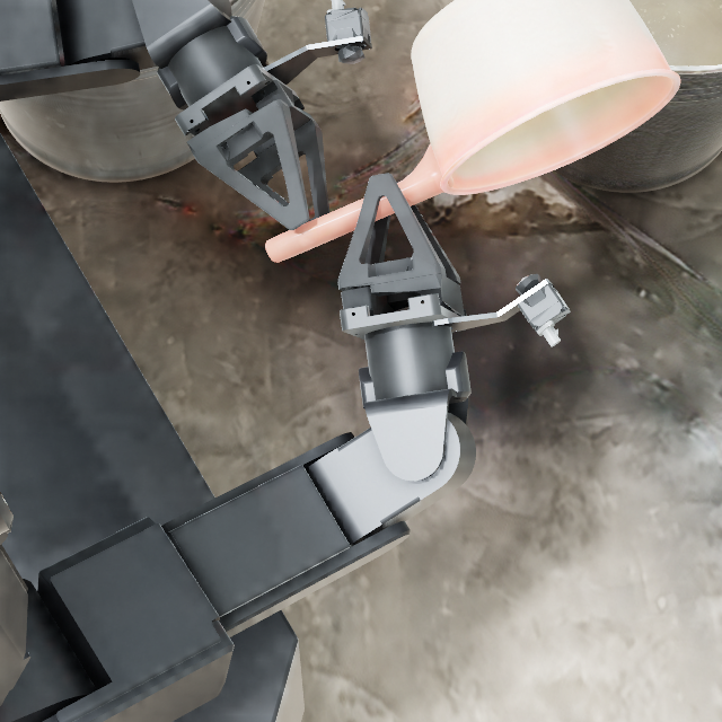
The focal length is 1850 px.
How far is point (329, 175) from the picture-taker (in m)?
1.680

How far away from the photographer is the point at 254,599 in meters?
1.143

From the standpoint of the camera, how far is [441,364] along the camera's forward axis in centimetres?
118.5

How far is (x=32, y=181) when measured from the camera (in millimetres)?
1679

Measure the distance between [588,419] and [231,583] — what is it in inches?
21.08

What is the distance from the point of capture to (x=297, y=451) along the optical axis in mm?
1572

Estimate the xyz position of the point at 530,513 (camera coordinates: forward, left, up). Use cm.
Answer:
(155.2, -14.2, -12.8)

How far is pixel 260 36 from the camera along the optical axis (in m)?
1.739

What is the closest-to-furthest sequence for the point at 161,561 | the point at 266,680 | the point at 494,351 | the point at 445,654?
1. the point at 161,561
2. the point at 266,680
3. the point at 445,654
4. the point at 494,351

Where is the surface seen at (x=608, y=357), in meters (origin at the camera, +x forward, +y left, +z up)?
(1.611, -0.216, 0.003)

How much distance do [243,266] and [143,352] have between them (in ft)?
0.389

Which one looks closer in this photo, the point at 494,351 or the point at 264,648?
the point at 264,648

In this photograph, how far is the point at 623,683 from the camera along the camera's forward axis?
1.495m

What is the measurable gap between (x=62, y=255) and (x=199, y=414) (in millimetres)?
266

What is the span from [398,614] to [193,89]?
503 mm

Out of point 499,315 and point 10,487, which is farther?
point 10,487

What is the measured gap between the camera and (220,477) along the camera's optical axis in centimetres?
156.2

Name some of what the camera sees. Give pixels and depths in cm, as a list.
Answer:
- plastic scoop (528, 112): 112.3 cm
